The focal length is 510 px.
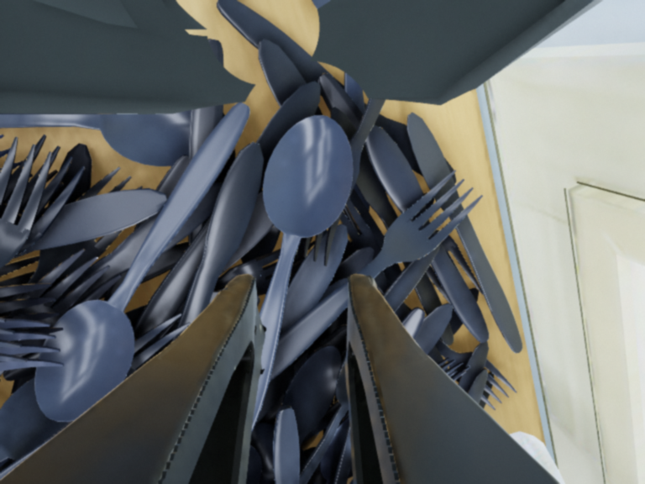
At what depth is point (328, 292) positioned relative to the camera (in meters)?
0.243

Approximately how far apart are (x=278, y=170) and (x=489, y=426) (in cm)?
17.2

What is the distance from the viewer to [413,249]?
24.3 cm

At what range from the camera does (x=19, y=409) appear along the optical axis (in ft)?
0.698

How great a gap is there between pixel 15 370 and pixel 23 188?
0.266ft

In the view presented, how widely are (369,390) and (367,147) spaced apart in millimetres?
179

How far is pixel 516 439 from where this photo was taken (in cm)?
30.9

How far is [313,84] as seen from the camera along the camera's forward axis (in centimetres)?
22.2

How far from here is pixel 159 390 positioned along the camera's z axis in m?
0.064

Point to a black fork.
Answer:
(9, 249)

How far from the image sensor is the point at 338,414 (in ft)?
0.821

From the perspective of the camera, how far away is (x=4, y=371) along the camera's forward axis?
0.214 metres

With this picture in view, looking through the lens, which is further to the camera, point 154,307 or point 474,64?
point 154,307

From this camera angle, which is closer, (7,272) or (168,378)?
(168,378)

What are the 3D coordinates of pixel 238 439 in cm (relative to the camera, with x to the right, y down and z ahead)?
(-1.5, 3.6, 9.2)

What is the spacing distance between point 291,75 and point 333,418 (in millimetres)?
165

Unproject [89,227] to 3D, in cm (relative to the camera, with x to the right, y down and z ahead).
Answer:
(-9.4, -0.6, 20.4)

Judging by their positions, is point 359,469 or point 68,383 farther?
point 68,383
